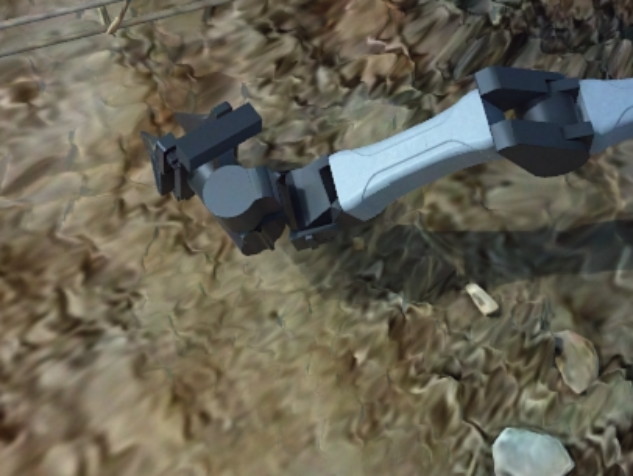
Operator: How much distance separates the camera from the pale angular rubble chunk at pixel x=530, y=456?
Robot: About 7.7 feet.
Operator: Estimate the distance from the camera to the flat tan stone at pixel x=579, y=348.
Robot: About 7.9 feet.
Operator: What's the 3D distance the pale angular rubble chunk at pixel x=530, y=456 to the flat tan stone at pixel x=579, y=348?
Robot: About 0.5 feet.
